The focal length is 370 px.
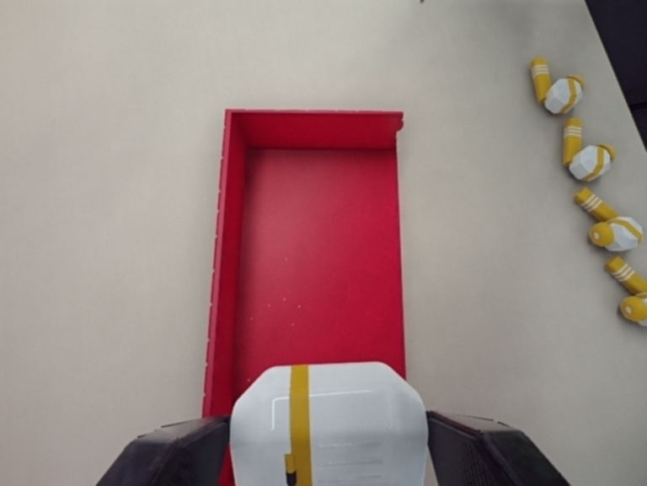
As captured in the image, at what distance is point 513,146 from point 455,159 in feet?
0.10

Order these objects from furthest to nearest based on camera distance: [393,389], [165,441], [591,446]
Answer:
[591,446] > [393,389] > [165,441]

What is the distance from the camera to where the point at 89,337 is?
161 millimetres

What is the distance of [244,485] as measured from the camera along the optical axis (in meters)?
0.08

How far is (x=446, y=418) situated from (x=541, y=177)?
14.9cm

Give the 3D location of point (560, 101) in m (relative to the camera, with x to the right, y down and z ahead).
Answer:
(0.112, -0.066, 0.175)

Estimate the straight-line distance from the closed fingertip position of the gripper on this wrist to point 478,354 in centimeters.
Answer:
9.8

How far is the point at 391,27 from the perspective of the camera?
0.20m

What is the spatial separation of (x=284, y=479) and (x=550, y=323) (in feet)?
0.46

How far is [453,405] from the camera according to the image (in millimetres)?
156

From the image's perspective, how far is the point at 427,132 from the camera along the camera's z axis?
0.18m

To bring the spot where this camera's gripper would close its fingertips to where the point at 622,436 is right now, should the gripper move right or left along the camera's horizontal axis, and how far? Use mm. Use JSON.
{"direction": "right", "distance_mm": 122}

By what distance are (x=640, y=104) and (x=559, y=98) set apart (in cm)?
105.1

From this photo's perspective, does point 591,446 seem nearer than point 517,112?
Yes

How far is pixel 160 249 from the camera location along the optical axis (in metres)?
0.17

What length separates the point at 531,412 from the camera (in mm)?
155

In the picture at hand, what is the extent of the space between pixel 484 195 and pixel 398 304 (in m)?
0.07

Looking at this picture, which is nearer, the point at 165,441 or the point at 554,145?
the point at 165,441

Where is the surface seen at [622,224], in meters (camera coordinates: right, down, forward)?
(0.127, -0.008, 0.159)

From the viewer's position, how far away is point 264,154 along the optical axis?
178 mm

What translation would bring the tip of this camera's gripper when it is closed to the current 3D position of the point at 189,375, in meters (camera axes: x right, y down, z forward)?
(-0.058, 0.015, 0.071)

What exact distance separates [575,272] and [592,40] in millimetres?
127

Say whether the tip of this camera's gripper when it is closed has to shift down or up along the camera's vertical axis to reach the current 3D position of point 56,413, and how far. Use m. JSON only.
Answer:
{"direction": "down", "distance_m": 0.030}

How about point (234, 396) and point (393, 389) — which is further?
point (234, 396)

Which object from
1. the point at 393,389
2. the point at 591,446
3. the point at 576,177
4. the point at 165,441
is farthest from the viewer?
the point at 576,177

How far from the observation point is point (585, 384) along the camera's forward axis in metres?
0.16

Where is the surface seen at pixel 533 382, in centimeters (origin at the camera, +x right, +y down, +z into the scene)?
(8.9, 5.9, 15.8)
